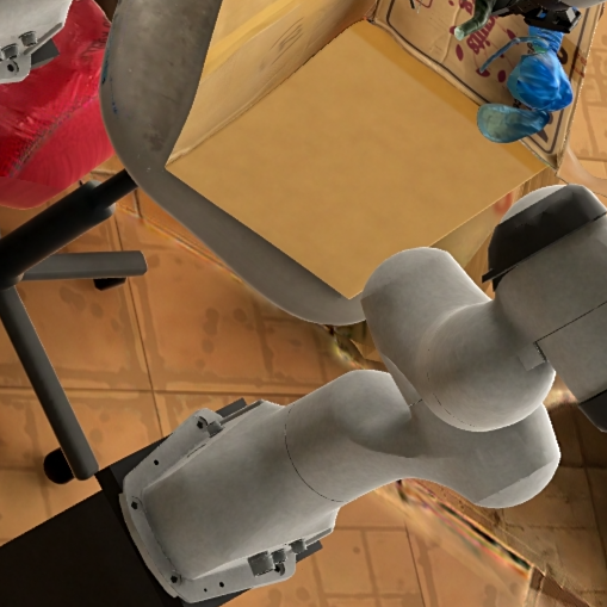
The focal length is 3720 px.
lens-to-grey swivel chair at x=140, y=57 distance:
4.09 meters.
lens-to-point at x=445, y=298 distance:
3.36 meters.
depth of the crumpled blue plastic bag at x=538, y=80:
3.88 meters.
